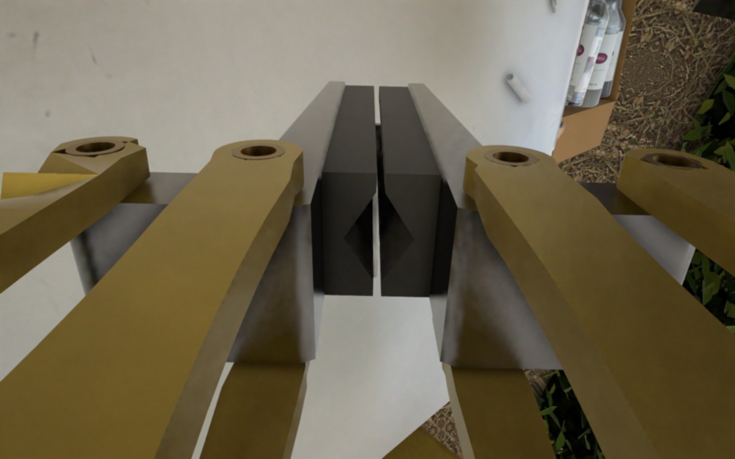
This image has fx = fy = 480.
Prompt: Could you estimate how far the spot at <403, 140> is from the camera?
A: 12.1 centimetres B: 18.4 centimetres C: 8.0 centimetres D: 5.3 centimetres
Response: C

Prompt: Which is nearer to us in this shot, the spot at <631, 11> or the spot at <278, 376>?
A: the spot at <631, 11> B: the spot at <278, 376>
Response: B

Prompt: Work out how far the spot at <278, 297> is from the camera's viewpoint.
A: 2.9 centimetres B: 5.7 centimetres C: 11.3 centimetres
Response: B

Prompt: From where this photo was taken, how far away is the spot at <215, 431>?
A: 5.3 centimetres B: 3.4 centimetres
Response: A

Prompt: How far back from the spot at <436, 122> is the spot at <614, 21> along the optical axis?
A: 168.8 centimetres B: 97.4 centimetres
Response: B

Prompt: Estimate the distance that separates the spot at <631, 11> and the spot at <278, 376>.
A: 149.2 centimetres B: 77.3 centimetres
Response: A

